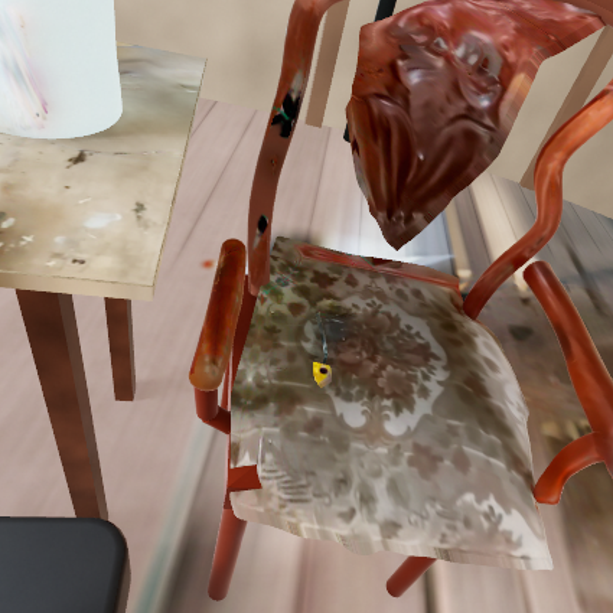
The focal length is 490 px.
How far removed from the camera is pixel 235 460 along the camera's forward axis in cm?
69.7

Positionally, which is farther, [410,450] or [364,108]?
[364,108]

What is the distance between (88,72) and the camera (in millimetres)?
541

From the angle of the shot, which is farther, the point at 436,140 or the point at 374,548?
the point at 436,140

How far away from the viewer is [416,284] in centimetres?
101.2

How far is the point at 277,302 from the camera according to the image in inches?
35.11

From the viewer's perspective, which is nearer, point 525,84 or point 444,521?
point 444,521

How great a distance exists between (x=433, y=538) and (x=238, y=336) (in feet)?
1.46

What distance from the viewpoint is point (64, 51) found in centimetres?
50.9

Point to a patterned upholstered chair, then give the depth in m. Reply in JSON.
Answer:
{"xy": [429, 101], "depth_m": 0.815}

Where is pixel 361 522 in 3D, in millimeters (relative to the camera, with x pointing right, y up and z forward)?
(76, -301, 683)

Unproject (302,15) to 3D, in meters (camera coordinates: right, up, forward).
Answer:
(-0.006, 0.413, 0.700)

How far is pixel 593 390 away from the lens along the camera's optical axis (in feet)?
2.45

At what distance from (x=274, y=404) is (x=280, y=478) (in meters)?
0.10

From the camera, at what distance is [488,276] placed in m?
0.98

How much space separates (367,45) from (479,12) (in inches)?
6.89

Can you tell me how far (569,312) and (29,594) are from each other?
983mm

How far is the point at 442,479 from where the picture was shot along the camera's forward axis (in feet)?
2.33
